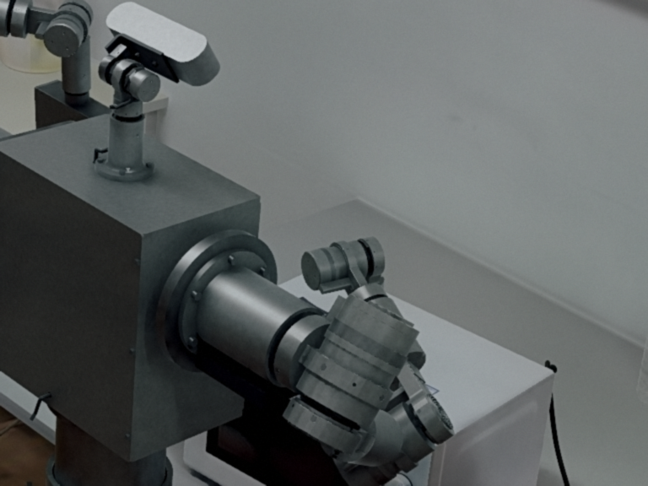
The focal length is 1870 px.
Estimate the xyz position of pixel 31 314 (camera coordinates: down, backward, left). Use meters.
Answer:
(0.084, -2.196, 0.343)

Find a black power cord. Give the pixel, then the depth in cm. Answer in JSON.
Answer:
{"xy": [552, 421], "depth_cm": 275.1}

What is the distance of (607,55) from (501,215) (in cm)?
41.6

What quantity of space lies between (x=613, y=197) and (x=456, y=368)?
2.434 ft

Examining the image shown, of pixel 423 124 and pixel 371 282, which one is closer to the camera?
pixel 371 282

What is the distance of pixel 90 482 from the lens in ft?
7.39

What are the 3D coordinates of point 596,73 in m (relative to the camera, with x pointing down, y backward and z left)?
(-0.294, -3.244, -0.474)

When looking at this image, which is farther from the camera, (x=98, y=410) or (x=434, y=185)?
(x=434, y=185)

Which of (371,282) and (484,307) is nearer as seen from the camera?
(371,282)

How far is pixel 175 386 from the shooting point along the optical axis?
2.13m

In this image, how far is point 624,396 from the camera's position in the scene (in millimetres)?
3160

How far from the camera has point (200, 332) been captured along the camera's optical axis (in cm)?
204.5

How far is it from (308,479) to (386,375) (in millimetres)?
760

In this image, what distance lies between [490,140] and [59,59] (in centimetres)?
116.1

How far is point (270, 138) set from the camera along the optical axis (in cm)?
391.2

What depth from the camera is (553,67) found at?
3.31 m

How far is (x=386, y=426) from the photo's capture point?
2.08 metres

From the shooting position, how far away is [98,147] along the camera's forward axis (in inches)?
86.24
